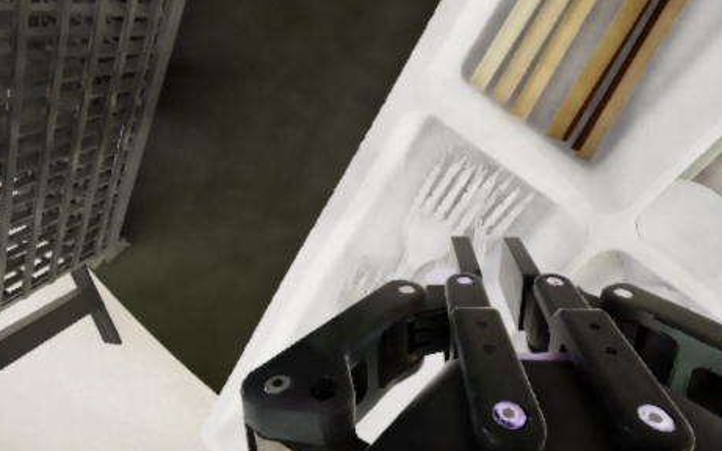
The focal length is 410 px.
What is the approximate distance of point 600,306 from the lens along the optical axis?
0.11m

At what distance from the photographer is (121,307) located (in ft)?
5.05

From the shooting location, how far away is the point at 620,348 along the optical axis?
8.2cm

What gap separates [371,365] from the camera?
0.10 m

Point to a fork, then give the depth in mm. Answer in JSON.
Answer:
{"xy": [429, 179], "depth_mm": 197}

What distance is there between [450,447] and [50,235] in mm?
235

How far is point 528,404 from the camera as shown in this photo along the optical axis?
0.226 ft

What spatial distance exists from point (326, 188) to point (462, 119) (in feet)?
0.33

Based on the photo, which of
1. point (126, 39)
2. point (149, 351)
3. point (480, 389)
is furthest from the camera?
point (149, 351)

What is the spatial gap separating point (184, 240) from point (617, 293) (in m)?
0.26

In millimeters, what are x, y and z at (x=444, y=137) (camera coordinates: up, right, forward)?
(43, 41, 195)

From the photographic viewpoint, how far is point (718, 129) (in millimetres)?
121

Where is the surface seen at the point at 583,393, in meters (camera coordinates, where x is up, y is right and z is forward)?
(-0.035, 0.046, 0.078)

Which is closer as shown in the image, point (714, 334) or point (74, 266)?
point (714, 334)

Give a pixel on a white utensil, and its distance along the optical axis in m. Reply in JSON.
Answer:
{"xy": [710, 252], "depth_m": 0.148}

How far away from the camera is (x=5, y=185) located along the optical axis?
7.14 inches

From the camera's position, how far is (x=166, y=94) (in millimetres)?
241

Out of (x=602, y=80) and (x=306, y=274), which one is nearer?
(x=602, y=80)

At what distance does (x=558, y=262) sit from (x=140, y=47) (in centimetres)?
21.2
